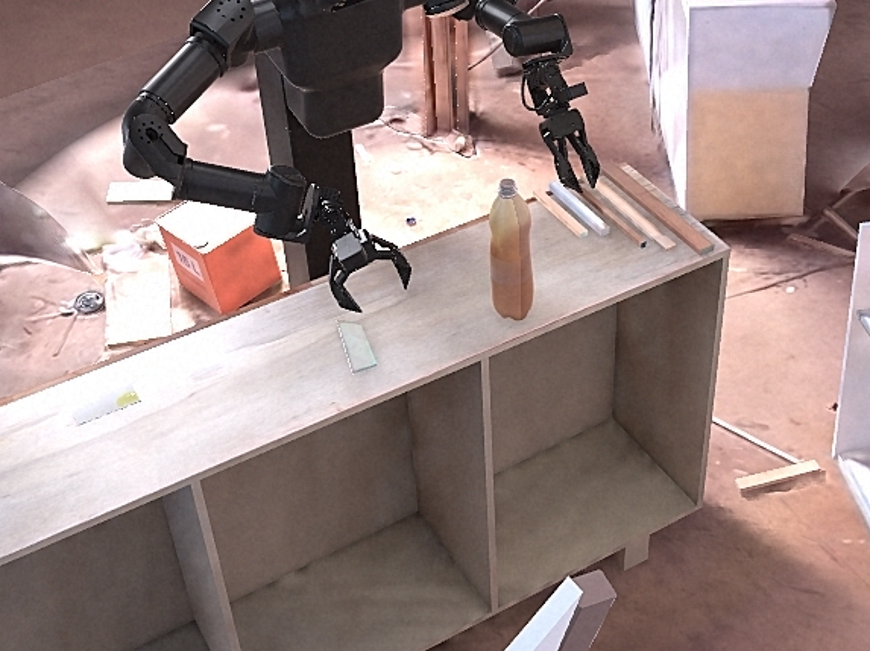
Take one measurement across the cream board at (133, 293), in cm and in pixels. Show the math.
Real span: about 20.3 cm
Opposite edges: (104, 295), (170, 292)
Apparent span = sqrt((170 - 104)^2 + (295 - 292)^2) = 66 px
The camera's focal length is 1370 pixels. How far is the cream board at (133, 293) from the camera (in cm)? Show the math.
Depth = focal length * real span / apparent span = 1370 * 20.3 / 66 = 421.4 cm
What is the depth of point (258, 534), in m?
3.141
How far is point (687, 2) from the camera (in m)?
3.838
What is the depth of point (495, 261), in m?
2.606
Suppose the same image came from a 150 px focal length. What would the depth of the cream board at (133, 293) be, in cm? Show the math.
Depth = focal length * real span / apparent span = 150 * 20.3 / 66 = 46.1 cm
